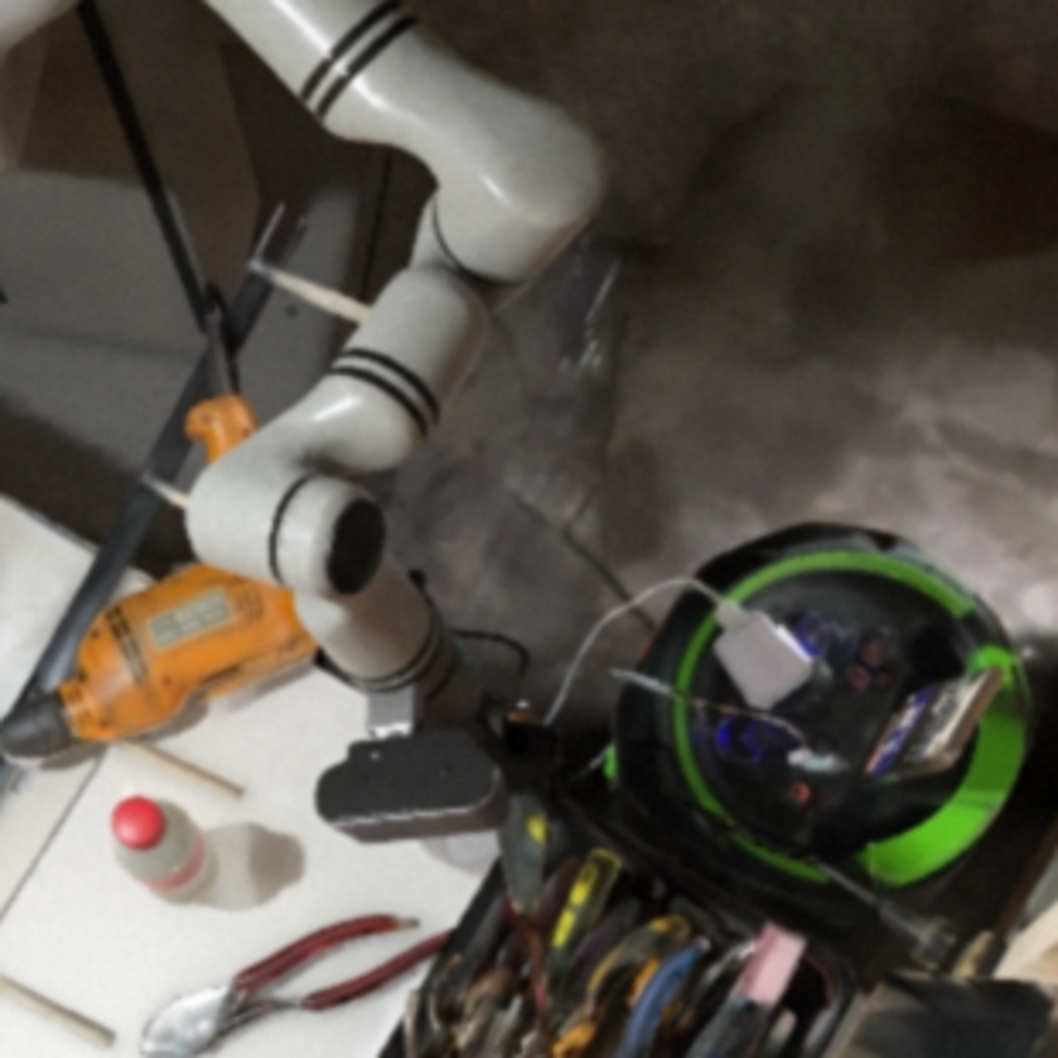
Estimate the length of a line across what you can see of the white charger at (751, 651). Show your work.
Actual size ≈ 7.4 cm
Edges: (717, 611), (787, 695)
Size in the image = √((787 − 717)² + (695 − 611)²) = 109 px
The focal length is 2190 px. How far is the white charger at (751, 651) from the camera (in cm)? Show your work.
Depth = focal length × actual size ÷ size in the image = 2190 × 7.4 ÷ 109 = 148.7 cm
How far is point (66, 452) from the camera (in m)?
2.03
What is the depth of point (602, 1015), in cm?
137.5
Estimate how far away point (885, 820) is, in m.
1.45
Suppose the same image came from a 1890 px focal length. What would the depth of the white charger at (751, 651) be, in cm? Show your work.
Depth = focal length × actual size ÷ size in the image = 1890 × 7.4 ÷ 109 = 128.3 cm
